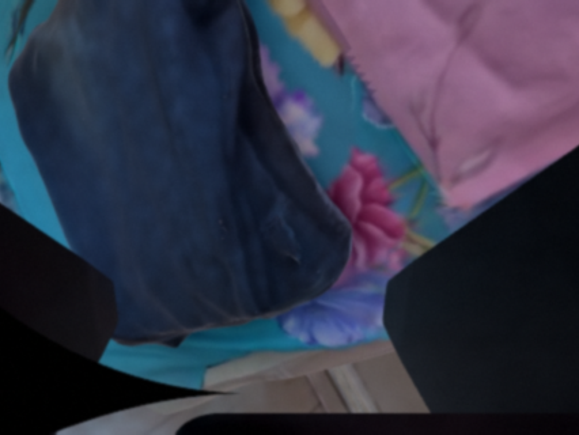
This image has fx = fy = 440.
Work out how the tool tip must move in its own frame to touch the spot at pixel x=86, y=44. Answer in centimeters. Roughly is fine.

11 to the left, 6 up, 23 forward

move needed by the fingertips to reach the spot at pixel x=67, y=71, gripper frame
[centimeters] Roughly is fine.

14 to the left, 4 up, 25 forward

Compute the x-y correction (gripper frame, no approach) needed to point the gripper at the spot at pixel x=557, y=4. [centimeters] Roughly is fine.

11 to the right, 7 up

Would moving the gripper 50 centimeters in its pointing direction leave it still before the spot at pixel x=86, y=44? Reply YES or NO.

NO

